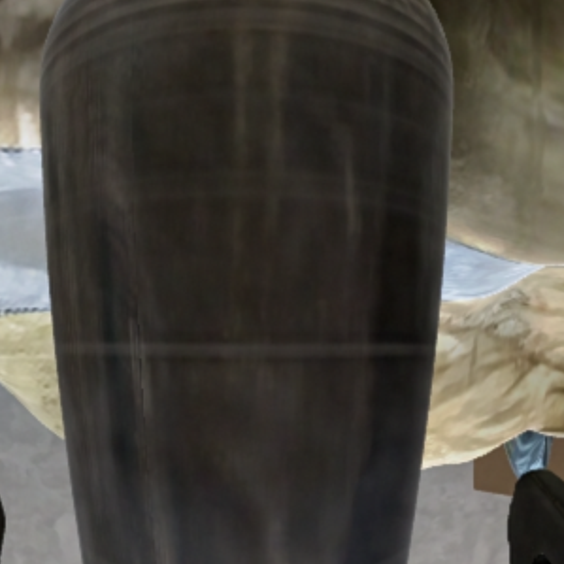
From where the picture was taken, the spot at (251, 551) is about 8.7 centimeters away.
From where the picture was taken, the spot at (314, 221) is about 8.9 centimeters away.
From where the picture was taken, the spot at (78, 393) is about 9.8 centimeters away.
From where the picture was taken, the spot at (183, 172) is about 8.8 centimeters away.
